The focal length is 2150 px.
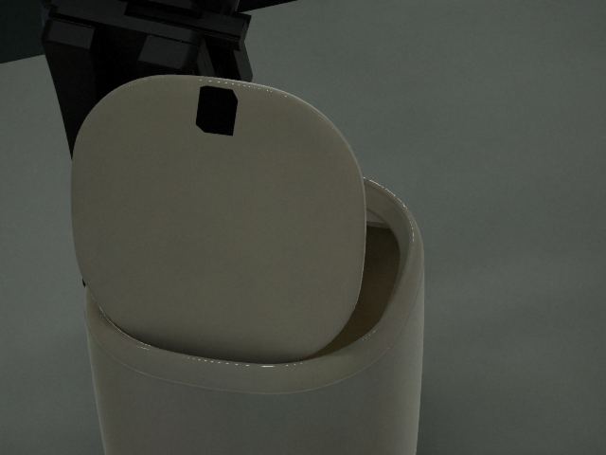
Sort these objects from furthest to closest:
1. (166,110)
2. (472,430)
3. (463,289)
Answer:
(463,289) → (472,430) → (166,110)

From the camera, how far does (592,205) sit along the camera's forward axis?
3.744 ft

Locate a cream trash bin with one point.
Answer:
[311,319]

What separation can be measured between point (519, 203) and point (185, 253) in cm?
37.1

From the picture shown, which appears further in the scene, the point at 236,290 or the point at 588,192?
the point at 588,192

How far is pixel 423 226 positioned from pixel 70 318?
0.19m

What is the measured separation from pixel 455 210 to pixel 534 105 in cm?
11.1

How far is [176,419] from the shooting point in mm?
838

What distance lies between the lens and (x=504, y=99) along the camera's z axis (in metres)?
1.22

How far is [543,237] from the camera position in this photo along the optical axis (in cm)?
112.0

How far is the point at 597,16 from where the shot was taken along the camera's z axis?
129.3cm

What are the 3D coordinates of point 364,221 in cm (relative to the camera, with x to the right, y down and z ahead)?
(2.2, -0.2, 78.6)

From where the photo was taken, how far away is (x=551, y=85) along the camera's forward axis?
4.048 feet

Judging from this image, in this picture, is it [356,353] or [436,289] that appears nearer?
[356,353]

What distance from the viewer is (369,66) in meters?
1.25

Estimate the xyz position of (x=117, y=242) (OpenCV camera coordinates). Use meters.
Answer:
(-0.070, 0.006, 0.816)

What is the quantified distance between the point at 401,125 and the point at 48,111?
0.658ft

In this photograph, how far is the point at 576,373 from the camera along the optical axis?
1033mm
